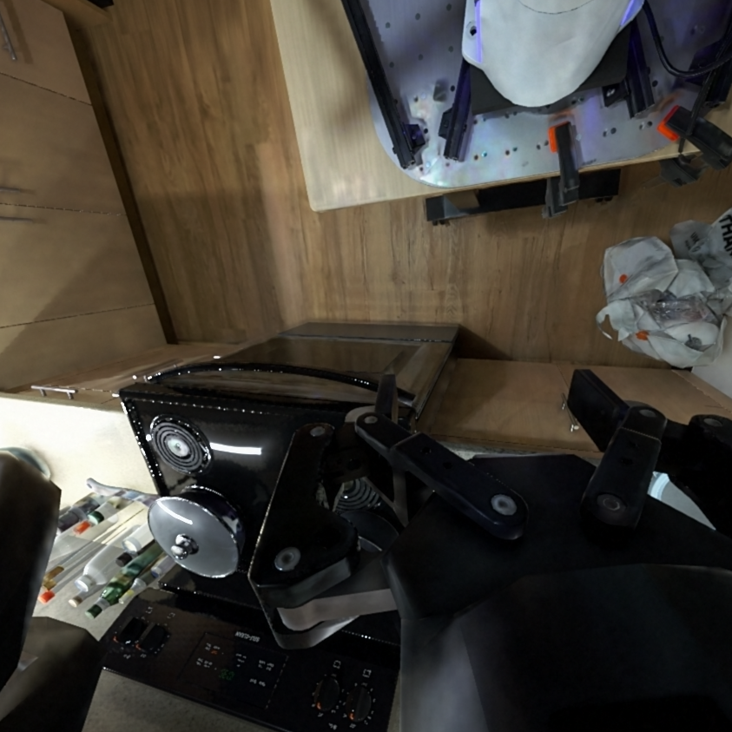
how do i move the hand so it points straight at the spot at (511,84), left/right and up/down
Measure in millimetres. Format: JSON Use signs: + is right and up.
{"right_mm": 77, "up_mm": 204}
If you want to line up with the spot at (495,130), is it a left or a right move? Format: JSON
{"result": "right"}
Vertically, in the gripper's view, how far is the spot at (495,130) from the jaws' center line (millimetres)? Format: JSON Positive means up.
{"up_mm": 173}
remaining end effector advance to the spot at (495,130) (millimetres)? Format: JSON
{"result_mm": 402}
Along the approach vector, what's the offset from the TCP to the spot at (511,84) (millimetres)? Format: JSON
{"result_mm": 337}
